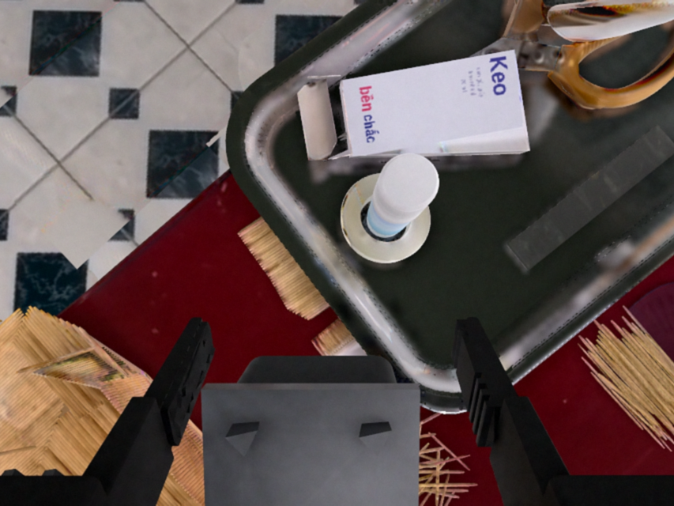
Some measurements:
does the white glue carton at (458, 109) sit closer to the lens than the point at (633, 500) does
Nope.
Estimate the true distance between the gold handled scissors at (536, 15) and the white glue carton at (458, 109).
About 7.5 centimetres.
If I'm looking through this camera, how far away is the gold handled scissors at (536, 15)?
About 24.5 centimetres.
Checking: how far is the toothpick at (652, 394) from my camera right now?
About 24.0 centimetres.
